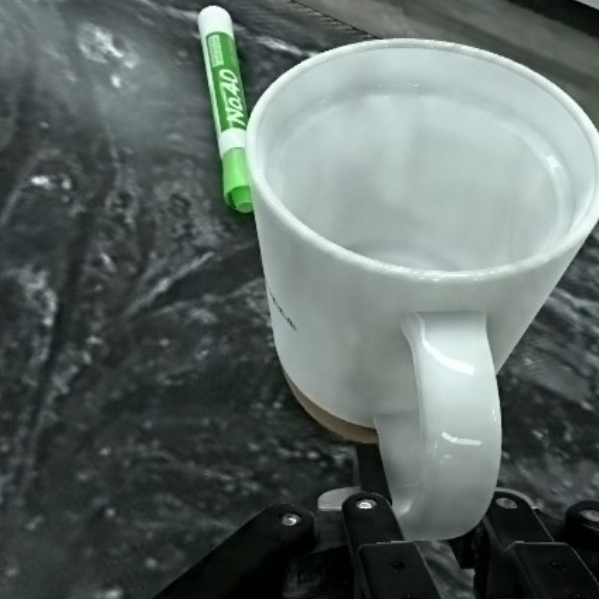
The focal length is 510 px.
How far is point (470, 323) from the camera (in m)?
0.108
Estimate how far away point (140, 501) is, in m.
0.205
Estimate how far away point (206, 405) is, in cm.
21.8
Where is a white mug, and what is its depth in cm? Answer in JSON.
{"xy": [377, 315], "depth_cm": 11.4}
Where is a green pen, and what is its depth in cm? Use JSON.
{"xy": [228, 118], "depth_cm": 24.6}
